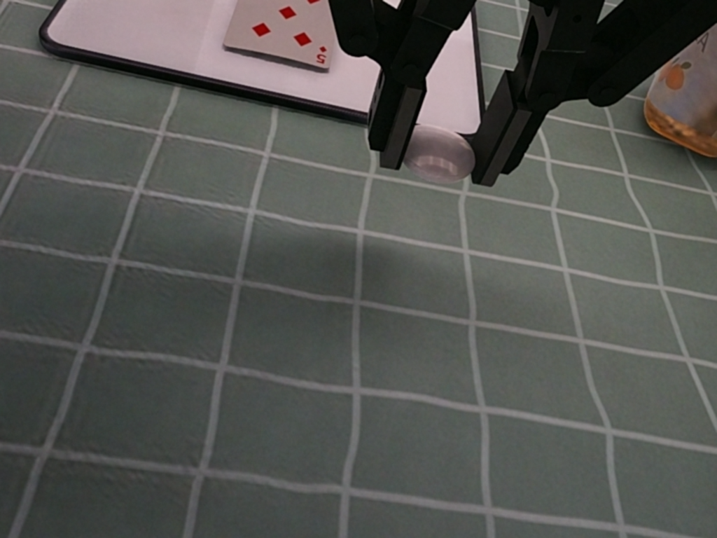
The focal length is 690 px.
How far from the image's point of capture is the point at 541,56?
0.21 meters

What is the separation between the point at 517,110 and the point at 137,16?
22.1 cm

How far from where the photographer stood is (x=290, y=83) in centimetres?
34.5

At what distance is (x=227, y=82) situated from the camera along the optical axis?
334 millimetres

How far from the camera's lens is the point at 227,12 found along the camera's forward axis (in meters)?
0.37

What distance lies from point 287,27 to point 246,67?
0.04 meters

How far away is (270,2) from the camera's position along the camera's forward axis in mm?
382

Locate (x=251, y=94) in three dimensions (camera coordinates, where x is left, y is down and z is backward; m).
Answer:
(0.052, -0.085, -0.335)

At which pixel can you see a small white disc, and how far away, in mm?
(439,158), 248 mm

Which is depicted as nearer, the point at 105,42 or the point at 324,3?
the point at 105,42

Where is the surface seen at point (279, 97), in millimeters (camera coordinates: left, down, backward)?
(38, -84, -336)

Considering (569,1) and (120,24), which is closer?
(569,1)

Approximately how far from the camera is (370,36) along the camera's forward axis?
0.20m

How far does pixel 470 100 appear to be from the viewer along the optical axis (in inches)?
14.60

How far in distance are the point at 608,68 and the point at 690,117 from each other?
197mm

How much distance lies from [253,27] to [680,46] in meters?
0.23

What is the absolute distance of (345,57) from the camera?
0.37 metres

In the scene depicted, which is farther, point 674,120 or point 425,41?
point 674,120
